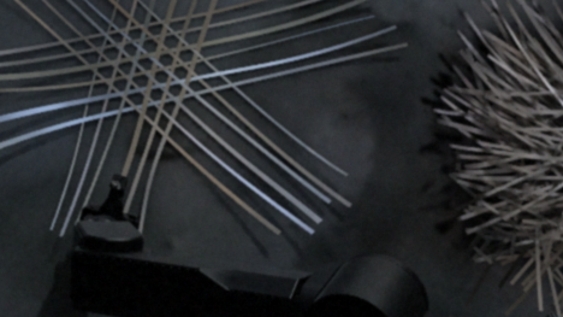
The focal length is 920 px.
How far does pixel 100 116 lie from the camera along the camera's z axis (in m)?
1.826

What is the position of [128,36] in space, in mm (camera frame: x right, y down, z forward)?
(-319, -252, 1907)

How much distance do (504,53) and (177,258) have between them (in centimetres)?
104.6

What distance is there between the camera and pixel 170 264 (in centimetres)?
115.2

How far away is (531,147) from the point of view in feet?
6.280

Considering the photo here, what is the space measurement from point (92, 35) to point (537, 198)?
96.5 centimetres

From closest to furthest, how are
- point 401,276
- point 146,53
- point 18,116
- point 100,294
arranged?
1. point 401,276
2. point 100,294
3. point 18,116
4. point 146,53

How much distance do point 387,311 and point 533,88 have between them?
42.48 inches

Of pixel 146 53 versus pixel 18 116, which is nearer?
pixel 18 116

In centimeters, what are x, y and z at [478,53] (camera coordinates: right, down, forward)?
(42.3, -22.5, 198.7)

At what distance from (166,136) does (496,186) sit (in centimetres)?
66.5

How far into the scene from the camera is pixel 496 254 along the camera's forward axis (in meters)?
1.784

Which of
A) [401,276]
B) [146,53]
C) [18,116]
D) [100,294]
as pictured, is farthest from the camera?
[146,53]

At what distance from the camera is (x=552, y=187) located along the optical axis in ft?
6.179

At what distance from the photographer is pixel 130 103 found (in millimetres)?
1850

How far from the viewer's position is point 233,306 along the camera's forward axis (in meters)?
1.111

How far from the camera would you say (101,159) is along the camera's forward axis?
5.845 feet

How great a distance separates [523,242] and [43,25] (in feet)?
3.463

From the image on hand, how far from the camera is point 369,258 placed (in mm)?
1099

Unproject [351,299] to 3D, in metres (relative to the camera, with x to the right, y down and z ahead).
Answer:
(0.078, 0.156, 1.028)

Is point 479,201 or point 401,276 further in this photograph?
point 479,201

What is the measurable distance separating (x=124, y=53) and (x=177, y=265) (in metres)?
0.844

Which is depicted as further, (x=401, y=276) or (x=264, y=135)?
(x=264, y=135)
